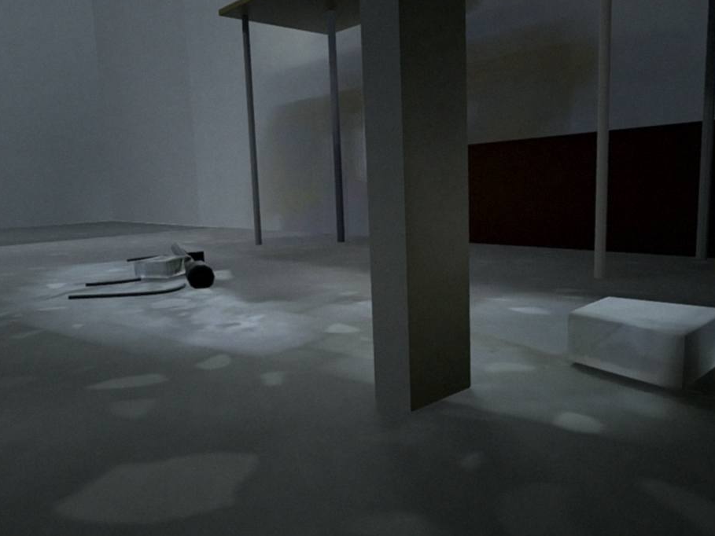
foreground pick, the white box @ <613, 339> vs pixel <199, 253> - the white box @ <613, 339>
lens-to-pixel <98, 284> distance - 114.3 centimetres
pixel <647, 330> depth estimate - 50.1 centimetres
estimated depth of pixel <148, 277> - 119.0 centimetres
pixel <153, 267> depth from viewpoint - 117.6 centimetres
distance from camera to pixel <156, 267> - 117.4 centimetres
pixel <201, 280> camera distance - 107.7 centimetres
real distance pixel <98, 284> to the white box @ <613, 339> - 96.0 centimetres
